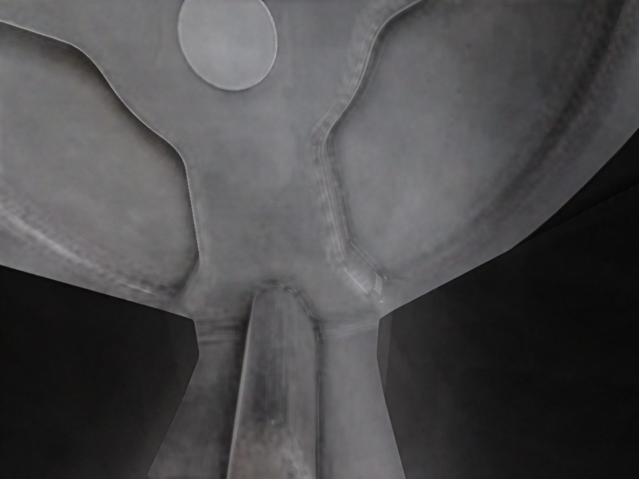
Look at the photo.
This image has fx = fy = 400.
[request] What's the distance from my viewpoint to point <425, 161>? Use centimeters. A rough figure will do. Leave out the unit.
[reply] 13
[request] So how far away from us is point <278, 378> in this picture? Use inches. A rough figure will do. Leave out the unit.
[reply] 5
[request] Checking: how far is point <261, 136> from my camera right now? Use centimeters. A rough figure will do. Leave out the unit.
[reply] 11
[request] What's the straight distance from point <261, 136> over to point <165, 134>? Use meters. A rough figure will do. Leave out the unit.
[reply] 0.03
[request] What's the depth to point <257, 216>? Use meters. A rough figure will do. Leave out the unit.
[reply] 0.13
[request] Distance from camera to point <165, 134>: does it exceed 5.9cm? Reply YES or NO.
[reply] YES
